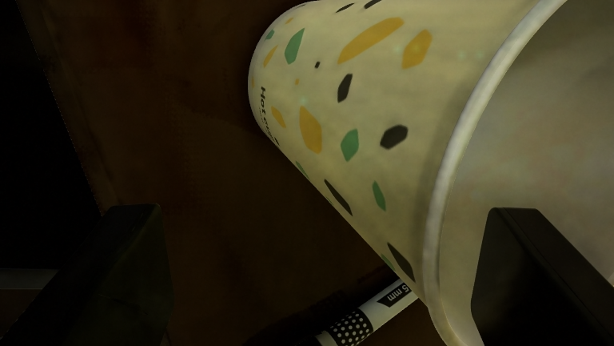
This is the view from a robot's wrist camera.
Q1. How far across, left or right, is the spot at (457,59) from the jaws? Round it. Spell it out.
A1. One inch to the right.

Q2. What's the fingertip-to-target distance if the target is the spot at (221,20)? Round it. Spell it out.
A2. Four inches.

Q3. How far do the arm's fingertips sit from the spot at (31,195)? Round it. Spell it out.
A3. Nine inches.

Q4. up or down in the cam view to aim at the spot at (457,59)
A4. Up.

